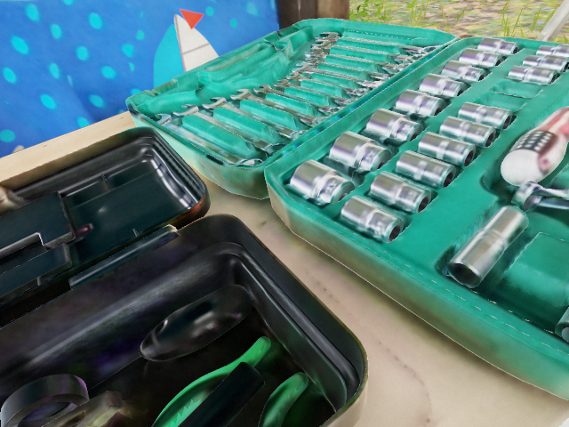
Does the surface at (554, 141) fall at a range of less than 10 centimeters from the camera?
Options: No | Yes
No
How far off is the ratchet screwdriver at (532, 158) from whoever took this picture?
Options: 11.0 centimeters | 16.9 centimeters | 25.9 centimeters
25.9 centimeters
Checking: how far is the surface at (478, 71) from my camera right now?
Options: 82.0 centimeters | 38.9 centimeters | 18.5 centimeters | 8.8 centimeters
38.9 centimeters
